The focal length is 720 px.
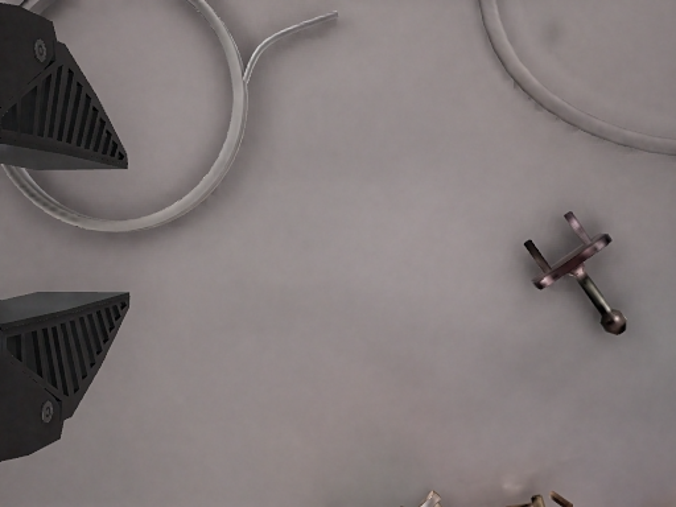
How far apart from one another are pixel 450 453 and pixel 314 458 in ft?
0.146

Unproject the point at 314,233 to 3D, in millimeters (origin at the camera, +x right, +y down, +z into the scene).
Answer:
(-8, -7, 235)

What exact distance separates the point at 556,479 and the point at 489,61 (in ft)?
0.444

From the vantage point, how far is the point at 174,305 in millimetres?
240

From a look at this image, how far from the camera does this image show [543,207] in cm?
23.0

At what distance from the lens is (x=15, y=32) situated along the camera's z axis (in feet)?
0.479

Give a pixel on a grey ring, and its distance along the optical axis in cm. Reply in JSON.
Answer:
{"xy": [140, 223], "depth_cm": 23.3}

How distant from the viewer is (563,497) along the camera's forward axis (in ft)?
0.763

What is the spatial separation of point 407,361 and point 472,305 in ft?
0.090

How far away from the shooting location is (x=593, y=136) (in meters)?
0.228

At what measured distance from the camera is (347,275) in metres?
0.235

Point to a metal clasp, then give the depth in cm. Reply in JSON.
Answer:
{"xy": [614, 321], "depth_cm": 22.2}

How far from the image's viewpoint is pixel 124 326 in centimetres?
24.1

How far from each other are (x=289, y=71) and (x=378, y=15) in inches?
1.32

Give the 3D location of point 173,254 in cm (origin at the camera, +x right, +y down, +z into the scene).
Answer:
(-5.4, 0.0, 23.9)

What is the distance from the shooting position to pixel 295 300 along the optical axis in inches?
9.32
